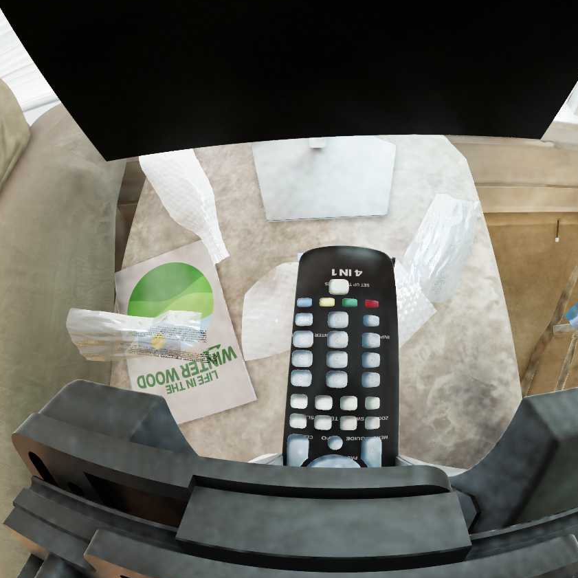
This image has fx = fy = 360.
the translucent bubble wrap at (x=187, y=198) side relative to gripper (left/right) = left
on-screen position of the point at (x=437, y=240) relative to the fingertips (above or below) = above
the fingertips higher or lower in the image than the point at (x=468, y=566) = higher
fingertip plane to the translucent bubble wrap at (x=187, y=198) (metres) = 0.352
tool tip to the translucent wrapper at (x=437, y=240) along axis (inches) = 12.9
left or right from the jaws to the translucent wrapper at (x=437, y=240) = right
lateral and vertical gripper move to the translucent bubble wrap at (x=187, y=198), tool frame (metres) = left 0.208; up 0.070
